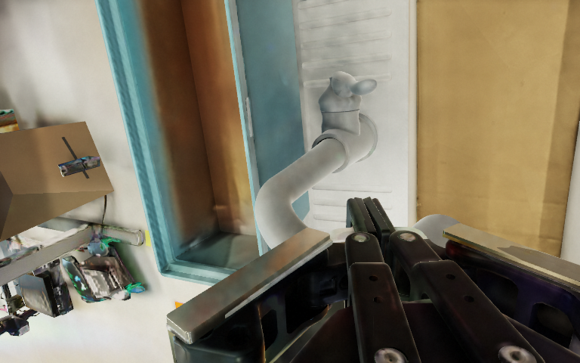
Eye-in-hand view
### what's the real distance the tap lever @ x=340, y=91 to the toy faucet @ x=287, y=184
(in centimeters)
Close to 12.0 cm.

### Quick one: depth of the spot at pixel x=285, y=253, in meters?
About 0.110 m from the camera.

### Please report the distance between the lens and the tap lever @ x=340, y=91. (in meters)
Maybe 0.280 m.

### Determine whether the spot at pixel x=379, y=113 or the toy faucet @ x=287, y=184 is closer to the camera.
Looks like the toy faucet @ x=287, y=184.

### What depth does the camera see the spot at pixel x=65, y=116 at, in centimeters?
It's about 142.3 cm away.

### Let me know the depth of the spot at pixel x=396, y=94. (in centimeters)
Depth: 32.3 cm.

